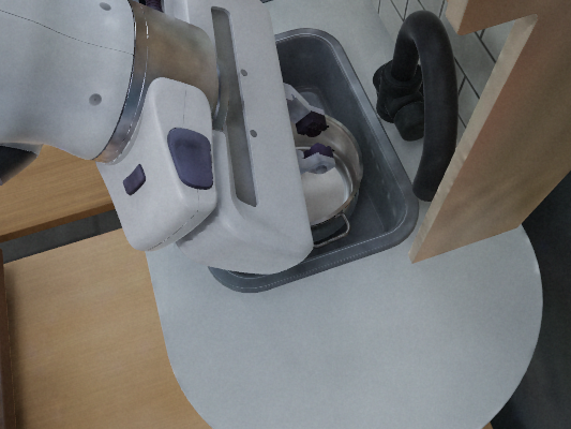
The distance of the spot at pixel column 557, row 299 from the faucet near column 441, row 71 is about 34 cm.
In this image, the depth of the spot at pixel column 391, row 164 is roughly 42 cm.
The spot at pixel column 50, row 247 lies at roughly 175 cm from the camera.
